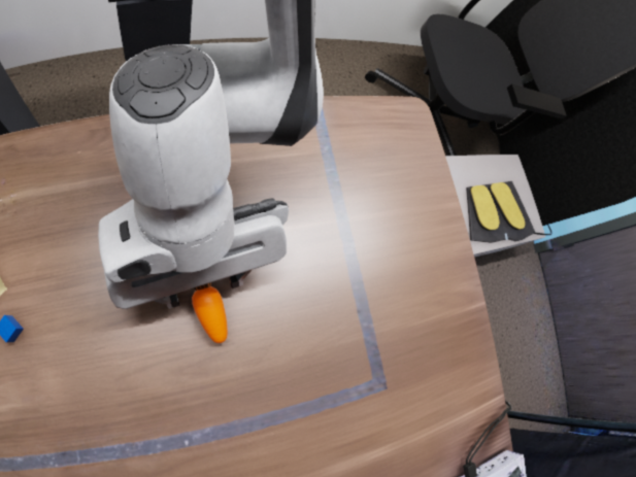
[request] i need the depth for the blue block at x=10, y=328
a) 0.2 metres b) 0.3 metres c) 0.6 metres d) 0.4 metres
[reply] d) 0.4 metres
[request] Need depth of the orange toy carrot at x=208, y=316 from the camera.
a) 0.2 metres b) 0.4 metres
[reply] b) 0.4 metres
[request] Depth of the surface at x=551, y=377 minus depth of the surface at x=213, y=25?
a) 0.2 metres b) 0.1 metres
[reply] a) 0.2 metres
